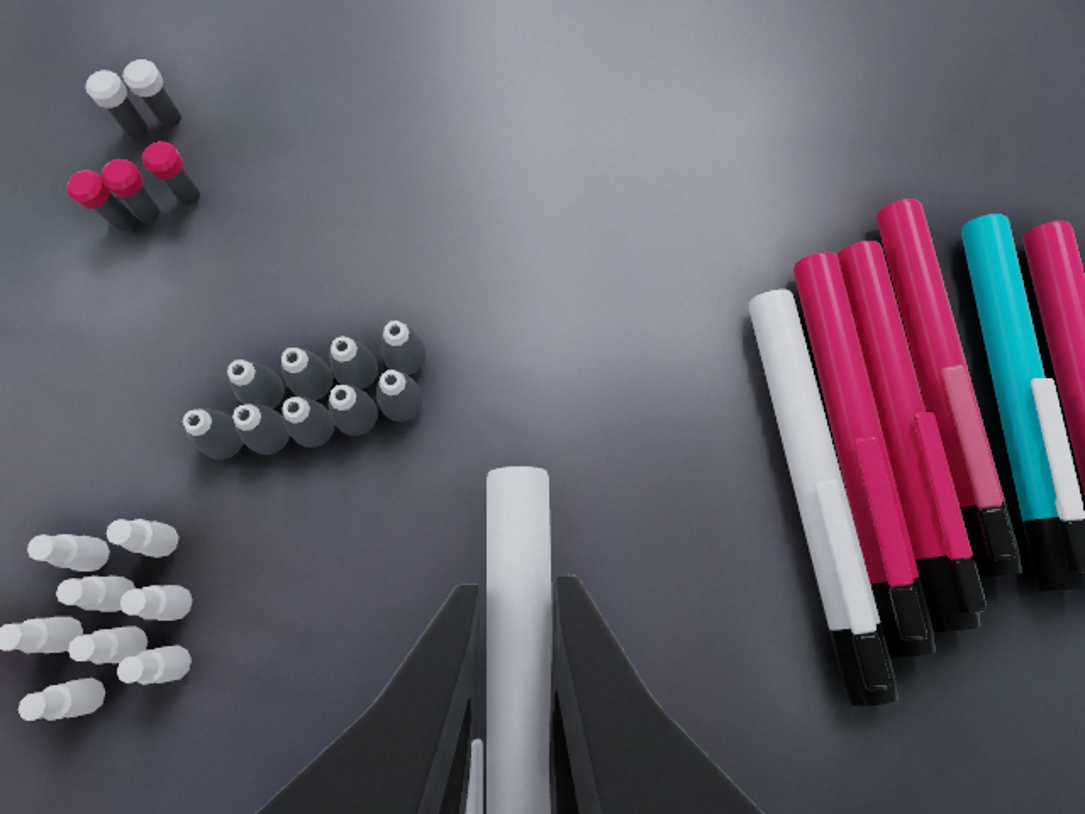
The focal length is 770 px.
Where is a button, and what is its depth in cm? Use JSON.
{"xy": [165, 156], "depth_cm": 15.7}
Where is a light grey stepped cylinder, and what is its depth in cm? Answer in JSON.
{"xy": [36, 708], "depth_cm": 12.7}
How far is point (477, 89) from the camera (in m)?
0.18
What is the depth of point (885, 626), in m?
0.15
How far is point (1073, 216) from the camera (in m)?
0.18
